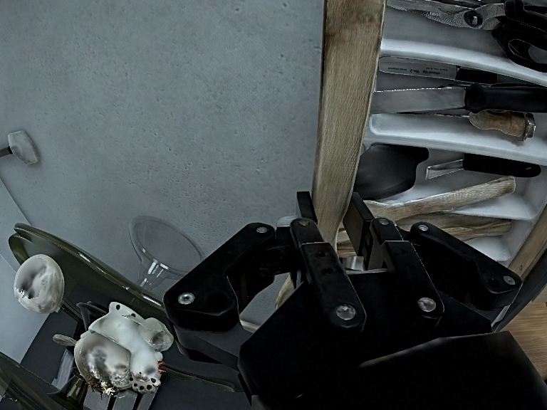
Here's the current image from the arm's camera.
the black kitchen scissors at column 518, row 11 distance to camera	6.0 inches
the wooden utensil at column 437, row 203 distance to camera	12.4 inches
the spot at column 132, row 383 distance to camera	6.2 inches
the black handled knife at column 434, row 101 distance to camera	9.6 inches
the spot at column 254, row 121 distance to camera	7.5 inches
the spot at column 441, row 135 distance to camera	10.7 inches
